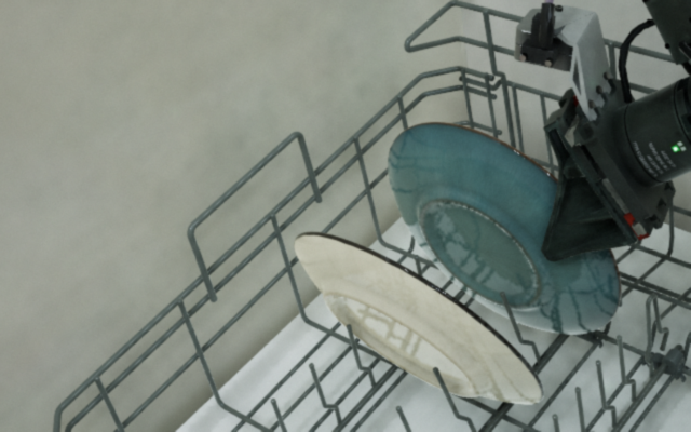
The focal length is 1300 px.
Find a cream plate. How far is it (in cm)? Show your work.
Location: (487, 362)
Edges: (293, 243), (533, 403)
Span in the image = sqrt((533 - 293)^2 + (403 - 243)^2) = 288 px
Physical span: about 21.0 cm
Distance from the camera = focal length * physical span / span in the image = 1300 * 21.0 / 288 = 94.8 cm
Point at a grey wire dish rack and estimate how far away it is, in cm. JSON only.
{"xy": [181, 296], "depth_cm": 99.2}
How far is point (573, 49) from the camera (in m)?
0.822
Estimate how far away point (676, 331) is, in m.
1.088
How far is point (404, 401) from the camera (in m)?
1.084
